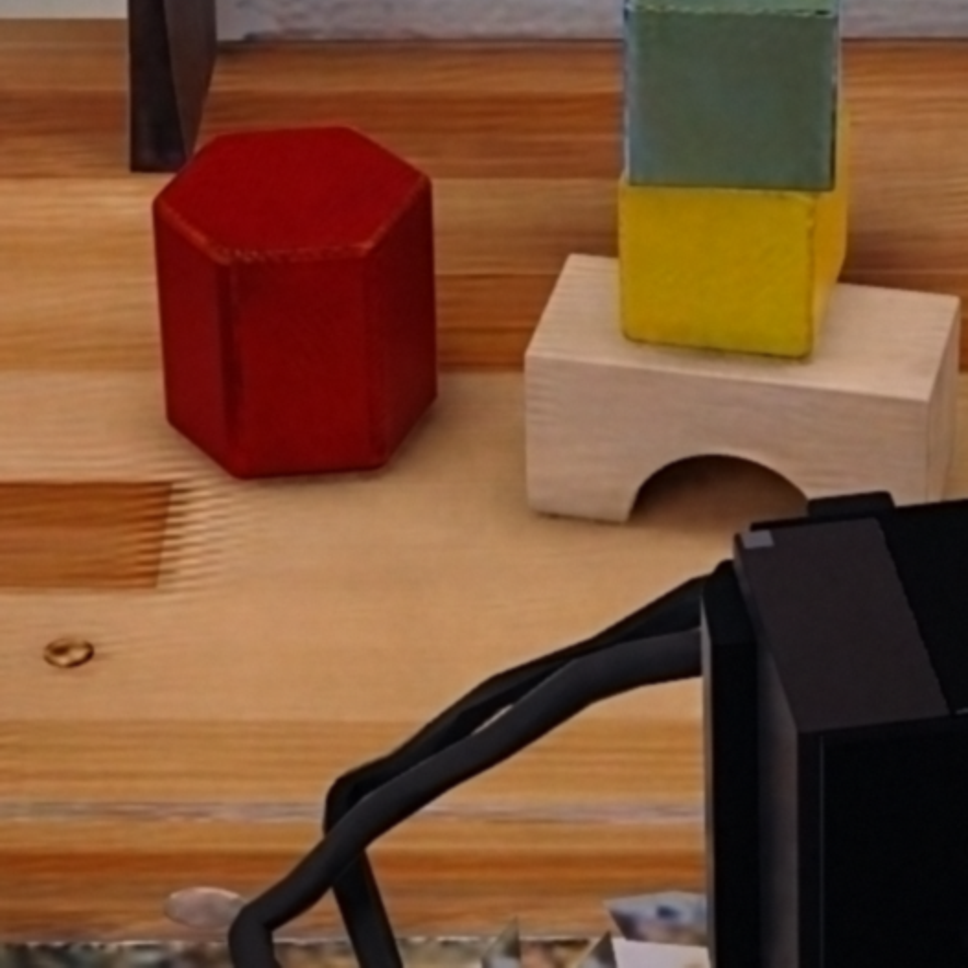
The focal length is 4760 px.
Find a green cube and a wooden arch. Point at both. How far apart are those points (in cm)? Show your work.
Green cube: at (738, 65), depth ≈ 67.1 cm
Wooden arch: at (891, 391), depth ≈ 69.1 cm
Offset across the image ≈ 5.1 cm
Depth offset = 69.1 − 67.1 = 2.0 cm
Straight-line distance = √(offset across the image² + depth offset²) = √(5.1² + 2.0²) = 5.5 cm
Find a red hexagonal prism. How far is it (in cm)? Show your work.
Location: (299, 229)
Edge pixels: (287, 128), (310, 474)
Span in pixels = √((310 − 287)² + (474 − 128)²) = 347 px
True span ≈ 5.4 cm
Depth = focal length × true span / span in pixels = 4760 × 5.4 / 347 = 74.1 cm
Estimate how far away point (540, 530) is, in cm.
71.3
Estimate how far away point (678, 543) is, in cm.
71.0
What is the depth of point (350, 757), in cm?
66.7
